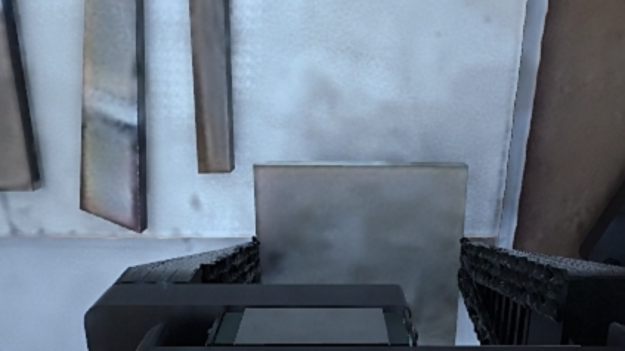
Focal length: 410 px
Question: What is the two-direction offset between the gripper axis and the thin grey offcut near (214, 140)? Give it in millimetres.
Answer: In the gripper's frame, pointing the fingers straight at the thin grey offcut near (214, 140) calls for a shift of 74 mm left and 38 mm up.

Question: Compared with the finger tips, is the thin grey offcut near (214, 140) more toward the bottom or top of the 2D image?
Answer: The thin grey offcut near (214, 140) is nearer the top of the 2D image than the finger tips.

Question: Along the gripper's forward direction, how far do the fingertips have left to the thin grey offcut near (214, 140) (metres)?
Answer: Projected onto the approach axis, the distance from the fingertips to the thin grey offcut near (214, 140) comes to 0.053 m.

